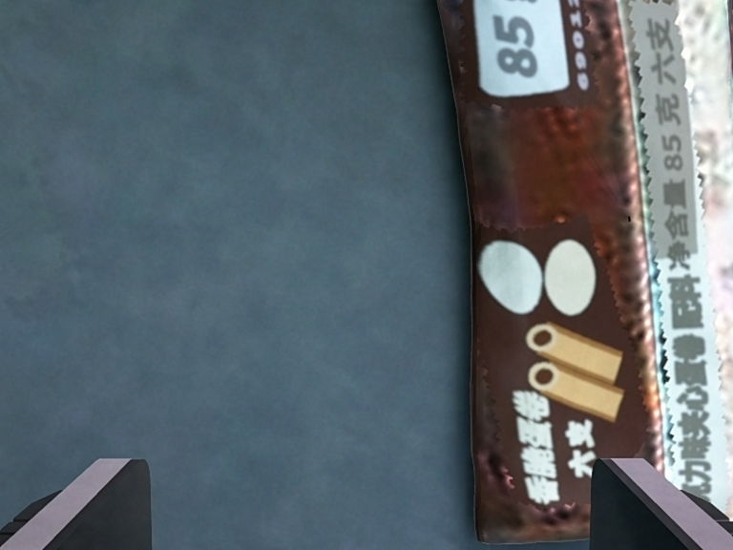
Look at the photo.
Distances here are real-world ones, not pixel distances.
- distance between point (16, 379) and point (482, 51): 18.7 cm
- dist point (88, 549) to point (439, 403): 16.7 cm
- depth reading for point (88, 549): 9.0 cm
